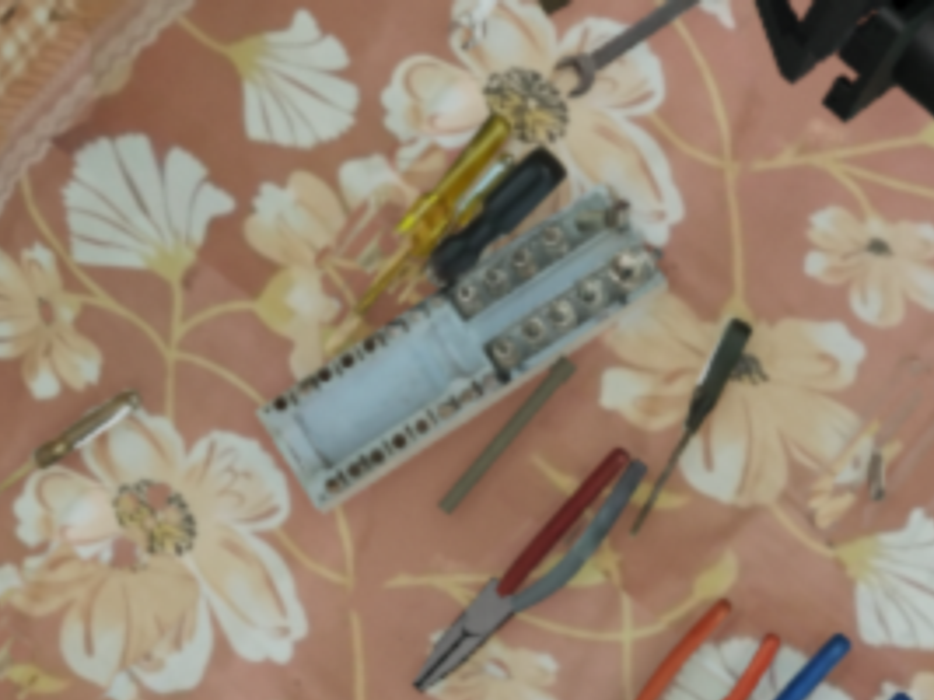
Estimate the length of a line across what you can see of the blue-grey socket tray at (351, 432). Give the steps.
Physical span ≈ 20.7 cm
Opposite edges: (287, 463), (636, 234)
Span in the image = sqrt((636 - 287)^2 + (463 - 234)^2) = 417 px
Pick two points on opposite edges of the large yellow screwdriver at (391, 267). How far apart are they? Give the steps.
Physical span ≈ 14.5 cm
Opposite edges: (329, 351), (503, 119)
Span in the image = sqrt((503 - 329)^2 + (351 - 119)^2) = 290 px
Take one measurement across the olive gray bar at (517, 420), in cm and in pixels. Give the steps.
Physical span ≈ 9.7 cm
Opposite edges: (441, 509), (569, 361)
Span in the image = sqrt((569 - 441)^2 + (509 - 361)^2) = 196 px
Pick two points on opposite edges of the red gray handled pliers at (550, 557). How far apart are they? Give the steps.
Physical span ≈ 15.4 cm
Opposite edges: (427, 689), (640, 462)
Span in the image = sqrt((640 - 427)^2 + (689 - 462)^2) = 311 px
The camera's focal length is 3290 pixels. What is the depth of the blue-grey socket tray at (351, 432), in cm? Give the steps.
Depth = focal length * physical span / span in the image = 3290 * 20.7 / 417 = 163.3 cm
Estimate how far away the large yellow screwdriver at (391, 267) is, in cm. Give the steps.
Depth = focal length * physical span / span in the image = 3290 * 14.5 / 290 = 164.5 cm
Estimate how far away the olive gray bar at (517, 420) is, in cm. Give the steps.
Depth = focal length * physical span / span in the image = 3290 * 9.7 / 196 = 162.8 cm
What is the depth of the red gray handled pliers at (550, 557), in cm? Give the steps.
Depth = focal length * physical span / span in the image = 3290 * 15.4 / 311 = 162.9 cm
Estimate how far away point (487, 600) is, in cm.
163.0
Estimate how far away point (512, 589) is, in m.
1.629
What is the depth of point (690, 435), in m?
1.622
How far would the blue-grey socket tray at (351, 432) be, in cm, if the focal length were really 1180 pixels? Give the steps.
Depth = focal length * physical span / span in the image = 1180 * 20.7 / 417 = 58.6 cm
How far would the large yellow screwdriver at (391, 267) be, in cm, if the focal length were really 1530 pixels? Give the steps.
Depth = focal length * physical span / span in the image = 1530 * 14.5 / 290 = 76.5 cm
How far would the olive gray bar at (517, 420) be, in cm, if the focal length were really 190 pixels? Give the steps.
Depth = focal length * physical span / span in the image = 190 * 9.7 / 196 = 9.4 cm
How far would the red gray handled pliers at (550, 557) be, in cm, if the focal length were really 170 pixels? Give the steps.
Depth = focal length * physical span / span in the image = 170 * 15.4 / 311 = 8.4 cm
